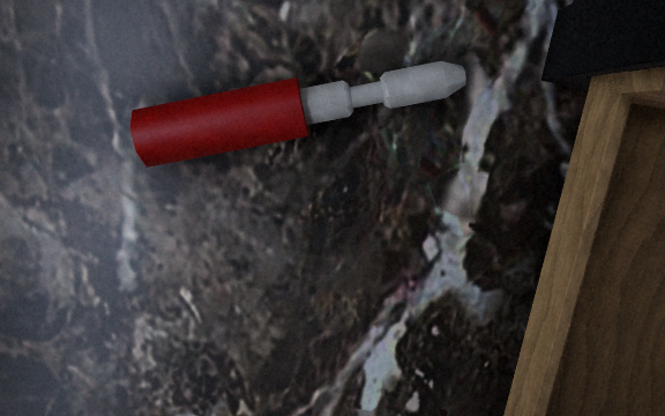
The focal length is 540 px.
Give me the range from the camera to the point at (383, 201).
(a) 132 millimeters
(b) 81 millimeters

(a)

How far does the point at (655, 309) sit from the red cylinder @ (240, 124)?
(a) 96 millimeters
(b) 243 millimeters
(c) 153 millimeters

(a)

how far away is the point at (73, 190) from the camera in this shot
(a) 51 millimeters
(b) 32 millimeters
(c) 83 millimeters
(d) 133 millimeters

(d)

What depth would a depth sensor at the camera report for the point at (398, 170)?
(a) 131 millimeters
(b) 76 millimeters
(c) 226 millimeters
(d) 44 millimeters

(a)

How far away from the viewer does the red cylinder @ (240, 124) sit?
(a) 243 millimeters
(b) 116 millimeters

(b)

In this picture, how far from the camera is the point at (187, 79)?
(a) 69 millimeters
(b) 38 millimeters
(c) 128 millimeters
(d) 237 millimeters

(c)

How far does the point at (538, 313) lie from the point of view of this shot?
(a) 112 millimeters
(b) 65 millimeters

(a)

